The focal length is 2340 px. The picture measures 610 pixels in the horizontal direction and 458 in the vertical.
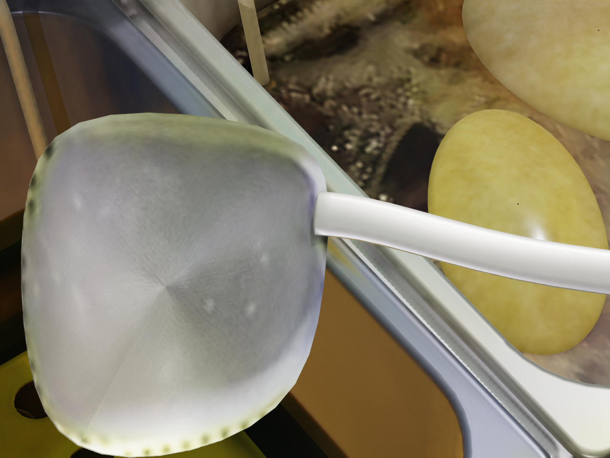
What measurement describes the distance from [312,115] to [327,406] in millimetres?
141

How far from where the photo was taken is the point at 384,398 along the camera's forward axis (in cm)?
89.0

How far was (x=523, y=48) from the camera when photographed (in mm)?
1027

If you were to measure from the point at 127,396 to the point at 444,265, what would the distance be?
0.33m

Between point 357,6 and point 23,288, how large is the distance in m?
0.43

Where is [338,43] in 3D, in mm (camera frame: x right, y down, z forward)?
(15, -83, 1045)

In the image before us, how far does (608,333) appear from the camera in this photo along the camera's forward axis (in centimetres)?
94.1

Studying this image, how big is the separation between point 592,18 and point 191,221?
15.52 inches

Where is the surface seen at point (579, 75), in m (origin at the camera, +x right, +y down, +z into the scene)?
(0.119, -0.066, 1.013)

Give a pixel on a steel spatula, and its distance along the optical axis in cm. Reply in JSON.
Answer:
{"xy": [171, 285], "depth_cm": 67.3}

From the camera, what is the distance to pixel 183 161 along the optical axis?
2.244ft

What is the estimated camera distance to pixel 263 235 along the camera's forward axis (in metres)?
0.68

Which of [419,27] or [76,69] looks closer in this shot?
[76,69]

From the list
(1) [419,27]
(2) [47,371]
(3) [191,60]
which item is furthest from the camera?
(1) [419,27]

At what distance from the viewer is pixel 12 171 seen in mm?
1026

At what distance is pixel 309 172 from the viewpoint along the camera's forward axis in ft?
2.24

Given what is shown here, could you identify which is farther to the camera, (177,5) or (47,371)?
(177,5)

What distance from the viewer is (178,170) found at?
2.242 feet
